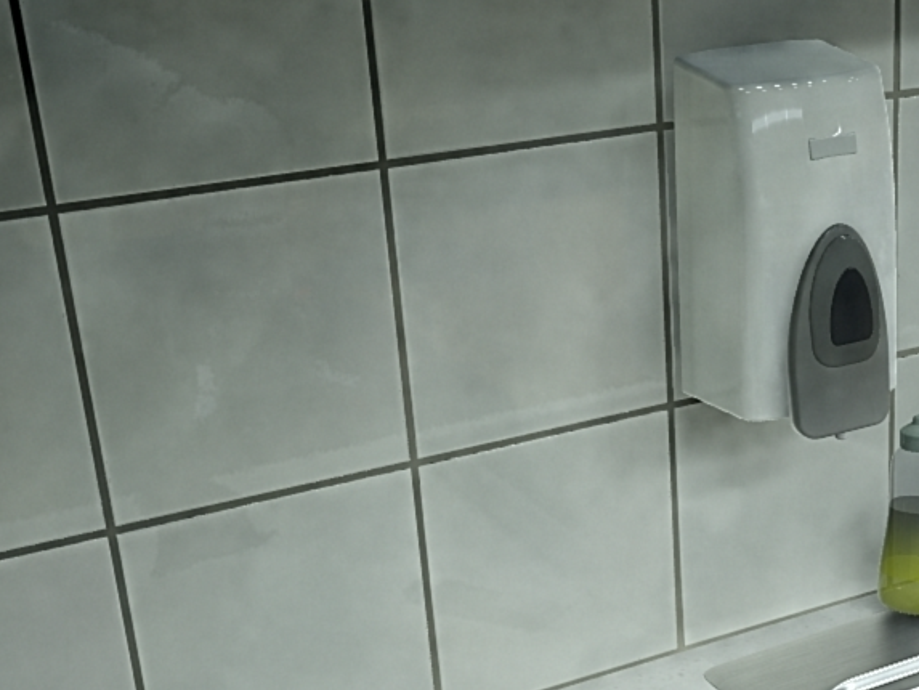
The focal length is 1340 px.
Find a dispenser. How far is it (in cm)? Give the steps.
Location: (858, 390)
Opposite edges: (838, 223), (838, 439)
Span in pixels = 439 - 223 = 216 px
True span ≈ 14.6 cm
Depth = focal length * true span / span in pixels = 1340 * 14.6 / 216 = 90.6 cm
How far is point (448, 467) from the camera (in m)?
0.92
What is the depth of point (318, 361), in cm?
86.2
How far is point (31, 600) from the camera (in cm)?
82.5
